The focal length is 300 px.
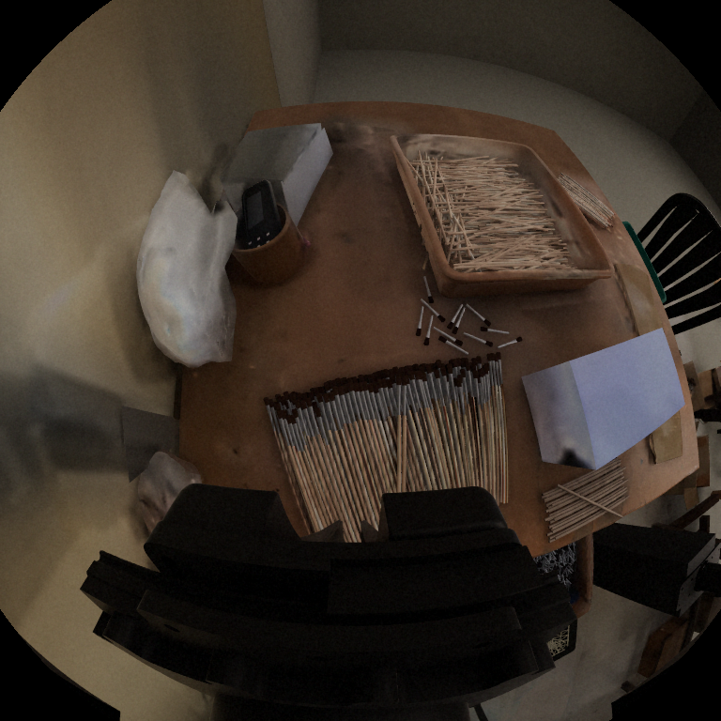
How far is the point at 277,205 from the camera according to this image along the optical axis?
35.0cm

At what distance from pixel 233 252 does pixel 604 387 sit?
0.445 metres

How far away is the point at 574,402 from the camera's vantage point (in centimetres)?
24.3

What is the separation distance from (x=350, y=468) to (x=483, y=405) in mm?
163

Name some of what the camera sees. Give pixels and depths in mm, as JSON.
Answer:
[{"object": "stick tray", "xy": [479, 219], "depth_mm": 382}, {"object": "white box", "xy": [635, 388], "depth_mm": 238}, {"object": "black chair", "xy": [675, 270], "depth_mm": 618}, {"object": "white bag", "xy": [178, 222], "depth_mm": 275}, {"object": "tan cardboard strip", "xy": [632, 280], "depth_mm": 392}]

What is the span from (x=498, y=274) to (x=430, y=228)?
96mm

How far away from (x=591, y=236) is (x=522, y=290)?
0.169 meters

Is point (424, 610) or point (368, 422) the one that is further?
point (368, 422)

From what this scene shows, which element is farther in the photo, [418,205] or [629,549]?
[629,549]

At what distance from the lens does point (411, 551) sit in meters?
0.035

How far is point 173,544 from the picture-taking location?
33 mm

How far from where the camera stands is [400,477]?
0.926ft

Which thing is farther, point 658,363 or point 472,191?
point 472,191

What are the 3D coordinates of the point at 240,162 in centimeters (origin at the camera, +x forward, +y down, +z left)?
(35.9, -29.5, 17.8)

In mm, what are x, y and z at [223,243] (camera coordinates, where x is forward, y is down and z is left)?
(300, -132, 154)

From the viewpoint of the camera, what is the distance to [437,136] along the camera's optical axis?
41.3 centimetres

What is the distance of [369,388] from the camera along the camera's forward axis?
0.314m

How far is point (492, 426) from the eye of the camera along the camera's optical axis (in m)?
0.312
